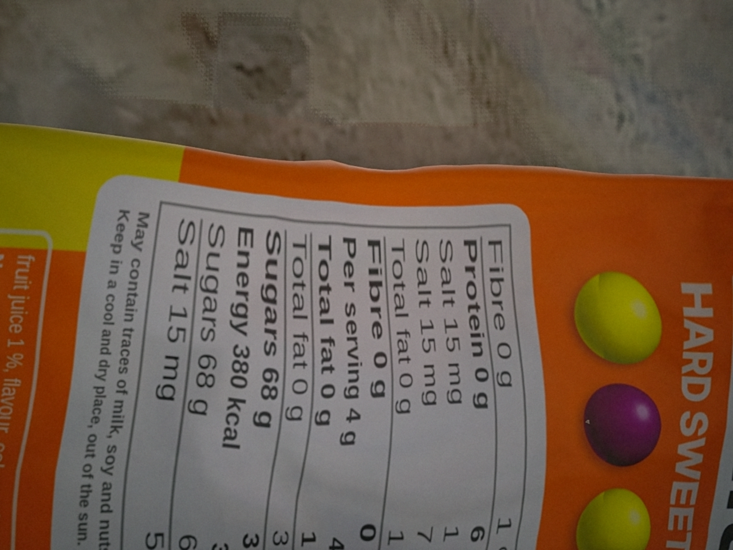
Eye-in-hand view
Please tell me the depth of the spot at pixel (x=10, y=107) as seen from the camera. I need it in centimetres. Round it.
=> 14 centimetres or so.
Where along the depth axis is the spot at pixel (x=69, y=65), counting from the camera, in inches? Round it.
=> It's about 5 inches away.
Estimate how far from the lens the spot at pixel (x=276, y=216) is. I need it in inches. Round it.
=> The depth is 3 inches.
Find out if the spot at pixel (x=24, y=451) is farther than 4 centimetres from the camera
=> yes
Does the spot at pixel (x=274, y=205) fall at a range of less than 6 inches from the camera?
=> yes
